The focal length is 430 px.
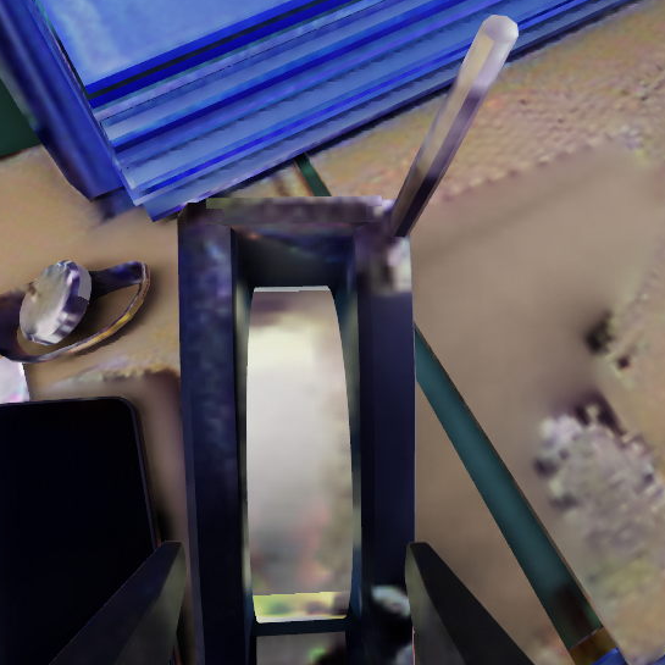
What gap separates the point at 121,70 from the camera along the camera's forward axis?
0.165 m

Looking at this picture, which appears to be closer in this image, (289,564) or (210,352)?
(289,564)

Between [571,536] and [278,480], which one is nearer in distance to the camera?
[278,480]

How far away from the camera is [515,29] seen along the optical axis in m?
0.070

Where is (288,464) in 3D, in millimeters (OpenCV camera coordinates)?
(-11, 28, 89)

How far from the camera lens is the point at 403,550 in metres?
0.132

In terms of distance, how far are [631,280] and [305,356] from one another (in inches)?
8.96

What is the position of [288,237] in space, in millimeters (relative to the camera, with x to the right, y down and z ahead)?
(-16, -30, 132)

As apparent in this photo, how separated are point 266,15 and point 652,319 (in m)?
0.244

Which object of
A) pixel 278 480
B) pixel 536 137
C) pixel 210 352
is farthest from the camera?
pixel 536 137

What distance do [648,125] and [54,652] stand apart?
408 mm

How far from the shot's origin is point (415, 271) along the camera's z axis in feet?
0.772

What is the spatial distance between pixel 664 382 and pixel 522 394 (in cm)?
7.5

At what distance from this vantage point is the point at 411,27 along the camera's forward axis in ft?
0.737

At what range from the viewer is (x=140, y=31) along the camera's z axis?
170mm

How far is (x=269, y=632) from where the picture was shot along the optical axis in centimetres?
13.8

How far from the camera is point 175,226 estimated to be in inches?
8.86

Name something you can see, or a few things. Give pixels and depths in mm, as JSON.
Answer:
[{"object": "slender faceted rod", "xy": [408, 210], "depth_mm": 114}]
